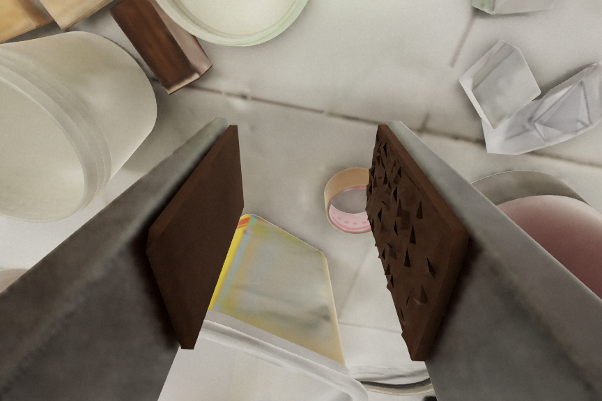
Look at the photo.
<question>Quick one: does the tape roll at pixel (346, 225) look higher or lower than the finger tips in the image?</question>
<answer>Lower.</answer>
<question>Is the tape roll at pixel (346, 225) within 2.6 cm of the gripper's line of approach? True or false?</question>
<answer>False.</answer>
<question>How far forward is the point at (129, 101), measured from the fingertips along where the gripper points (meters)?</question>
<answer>0.039 m.</answer>
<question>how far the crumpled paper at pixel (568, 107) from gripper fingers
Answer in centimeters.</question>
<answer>12.3 cm.</answer>
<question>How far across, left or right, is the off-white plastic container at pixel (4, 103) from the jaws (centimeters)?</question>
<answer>Left by 11.7 cm.</answer>
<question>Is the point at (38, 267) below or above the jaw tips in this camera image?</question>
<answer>Below.</answer>
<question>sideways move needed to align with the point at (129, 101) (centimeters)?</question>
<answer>Left by 6.7 cm.</answer>
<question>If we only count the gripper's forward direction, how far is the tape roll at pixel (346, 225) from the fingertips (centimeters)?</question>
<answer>5.9 cm.</answer>
